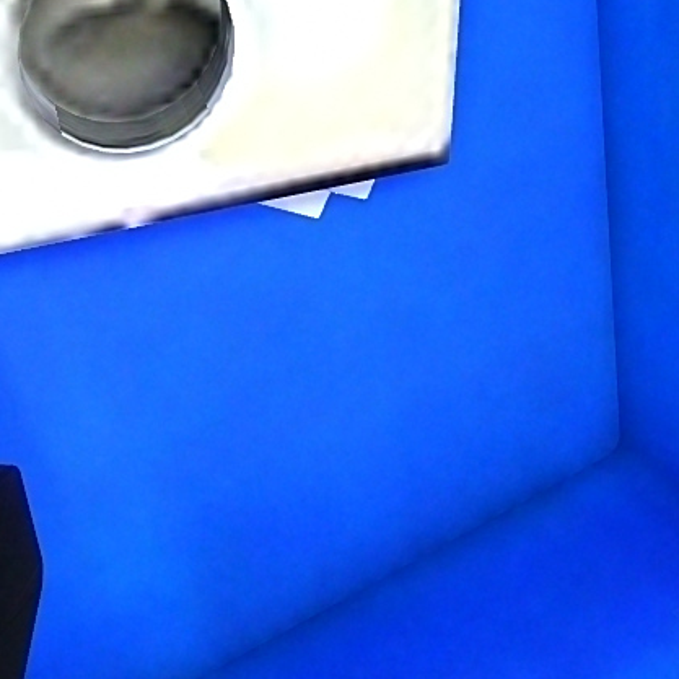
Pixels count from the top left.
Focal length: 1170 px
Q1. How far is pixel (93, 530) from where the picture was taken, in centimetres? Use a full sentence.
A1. In this image, the depth of pixel (93, 530) is roughly 40.7 cm.

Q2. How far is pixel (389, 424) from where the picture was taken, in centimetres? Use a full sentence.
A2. In this image, the depth of pixel (389, 424) is roughly 44.5 cm.

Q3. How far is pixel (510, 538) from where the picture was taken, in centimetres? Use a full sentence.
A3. In this image, the depth of pixel (510, 538) is roughly 49.4 cm.

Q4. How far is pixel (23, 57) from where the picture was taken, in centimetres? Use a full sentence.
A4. In this image, the depth of pixel (23, 57) is roughly 30.4 cm.

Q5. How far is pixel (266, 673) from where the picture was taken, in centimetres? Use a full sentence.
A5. In this image, the depth of pixel (266, 673) is roughly 46.7 cm.

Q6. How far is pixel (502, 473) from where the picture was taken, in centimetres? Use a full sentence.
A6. In this image, the depth of pixel (502, 473) is roughly 49.0 cm.

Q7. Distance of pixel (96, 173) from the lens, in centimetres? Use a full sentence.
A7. Pixel (96, 173) is at a depth of 31.1 cm.

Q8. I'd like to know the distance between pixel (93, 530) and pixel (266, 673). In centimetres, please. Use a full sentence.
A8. The segment joining pixel (93, 530) and pixel (266, 673) has a length of 10.5 cm.

